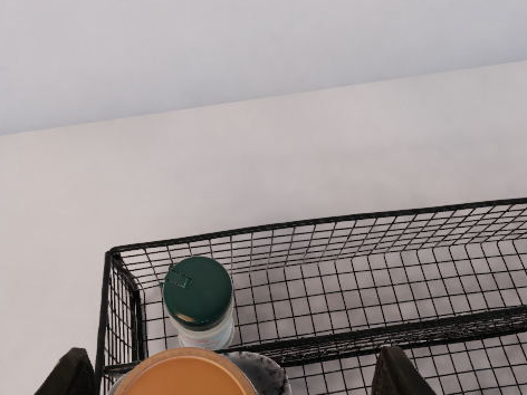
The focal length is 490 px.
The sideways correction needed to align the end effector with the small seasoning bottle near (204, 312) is 1.6 centimeters to the left.
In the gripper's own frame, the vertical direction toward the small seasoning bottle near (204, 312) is down.
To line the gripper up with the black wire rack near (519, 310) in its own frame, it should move 13.6 centimeters to the right and 5.5 centimeters down.
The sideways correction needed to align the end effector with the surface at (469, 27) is 21.7 centimeters to the right.
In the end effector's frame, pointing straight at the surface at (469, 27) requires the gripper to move up.
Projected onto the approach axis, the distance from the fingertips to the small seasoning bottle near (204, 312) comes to 8.9 centimeters.
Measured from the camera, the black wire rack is 23.5 centimeters away.
